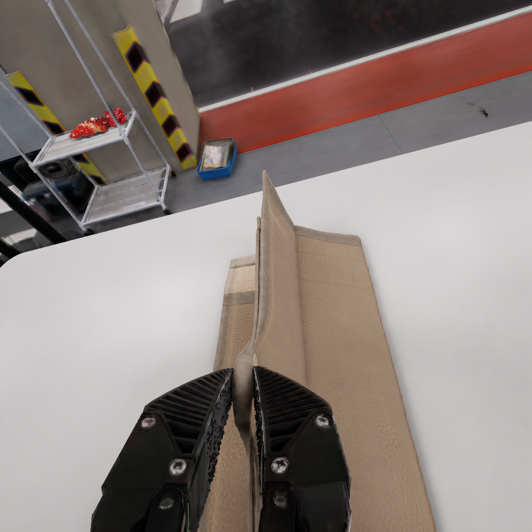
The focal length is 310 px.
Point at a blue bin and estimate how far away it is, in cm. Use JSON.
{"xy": [219, 167], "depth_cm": 193.4}
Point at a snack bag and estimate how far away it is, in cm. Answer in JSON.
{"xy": [85, 130], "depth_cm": 162.7}
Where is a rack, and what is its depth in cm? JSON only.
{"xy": [146, 197], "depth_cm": 188.7}
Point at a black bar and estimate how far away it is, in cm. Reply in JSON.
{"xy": [21, 207], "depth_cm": 164.0}
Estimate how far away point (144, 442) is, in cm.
10.1
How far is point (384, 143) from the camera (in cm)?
175.9
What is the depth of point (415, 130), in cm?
176.0
